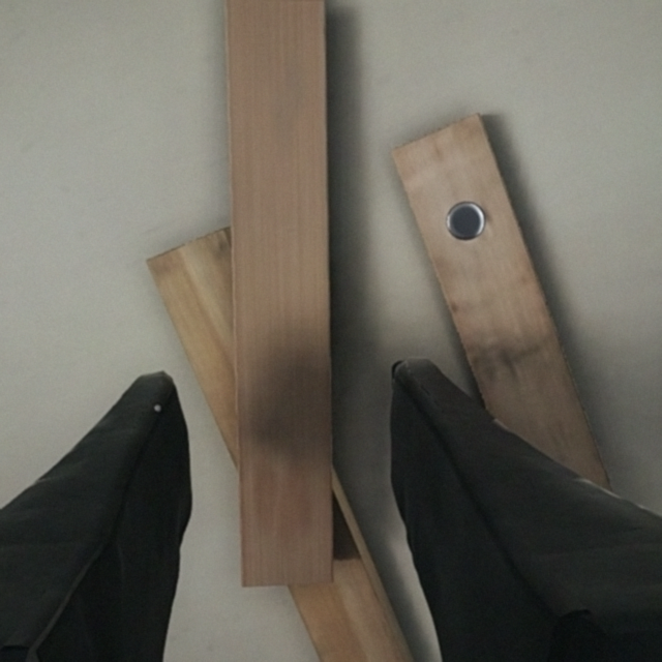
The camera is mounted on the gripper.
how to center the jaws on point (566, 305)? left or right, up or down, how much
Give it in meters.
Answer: right: 0.055 metres; up: 0.005 metres
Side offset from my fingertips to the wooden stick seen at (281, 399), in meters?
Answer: left: 0.001 metres
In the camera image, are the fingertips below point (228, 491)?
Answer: no
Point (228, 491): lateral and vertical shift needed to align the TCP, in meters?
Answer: left: 0.013 metres; down: 0.038 metres
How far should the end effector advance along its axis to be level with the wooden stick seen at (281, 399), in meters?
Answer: 0.015 metres
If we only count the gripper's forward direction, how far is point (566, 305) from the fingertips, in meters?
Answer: 0.024 metres
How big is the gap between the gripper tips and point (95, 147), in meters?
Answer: 0.070 metres
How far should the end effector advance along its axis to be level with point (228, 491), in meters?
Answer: 0.025 metres
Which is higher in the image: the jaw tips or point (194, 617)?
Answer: the jaw tips
